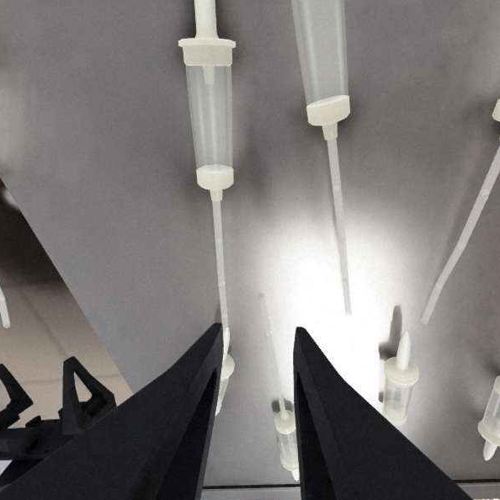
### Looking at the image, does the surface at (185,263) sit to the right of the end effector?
no

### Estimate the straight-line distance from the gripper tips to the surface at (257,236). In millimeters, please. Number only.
49

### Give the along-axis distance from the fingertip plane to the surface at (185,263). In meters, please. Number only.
0.045

